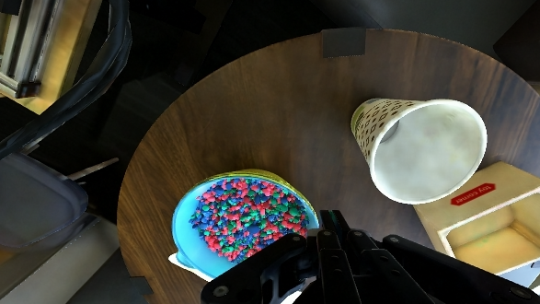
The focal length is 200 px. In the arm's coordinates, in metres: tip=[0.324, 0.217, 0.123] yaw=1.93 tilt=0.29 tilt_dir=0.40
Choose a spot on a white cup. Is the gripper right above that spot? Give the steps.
White cup: at (440, 137)
Where the gripper would land: (313, 156)
Offset right in the image ≈ 0.112 m
Offset up in the image ≈ 0.054 m
Image right, in the arm's axes = (cos(yaw), sin(yaw)) = (cos(1.93), sin(1.93)) = (-0.352, 0.936)
Image up, in the arm's axes = (-sin(yaw), cos(yaw)) = (-0.936, -0.352)
Move = offset right * image right + offset up * image up = 0.112 * (-0.352, 0.936) + 0.054 * (-0.936, -0.352) = (-0.090, 0.086) m
Goal = tip + move = (0.324, 0.217) + (-0.090, 0.086) = (0.234, 0.303) m
Length of the move = sqrt((-0.090)^2 + 0.086^2) = 0.124 m
Lined up (within 0.02 m)? 0.124 >= 0.02, so no
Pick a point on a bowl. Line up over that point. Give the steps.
Bowl: at (200, 256)
Where the gripper would land: (313, 156)
Offset right in the image ≈ -0.149 m
Offset up in the image ≈ -0.119 m
Image right, in the arm's axes = (cos(yaw), sin(yaw)) = (cos(1.93), sin(1.93)) = (-0.352, 0.936)
Image up, in the arm's axes = (-sin(yaw), cos(yaw)) = (-0.936, -0.352)
Move = offset right * image right + offset up * image up = -0.149 * (-0.352, 0.936) + (-0.119) * (-0.936, -0.352) = (0.164, -0.098) m
Goal = tip + move = (0.324, 0.217) + (0.164, -0.098) = (0.488, 0.119) m
Length of the move = sqrt(0.164^2 + (-0.098)^2) = 0.191 m
Lined up to begin with (within 0.02 m)? 0.191 >= 0.02, so no
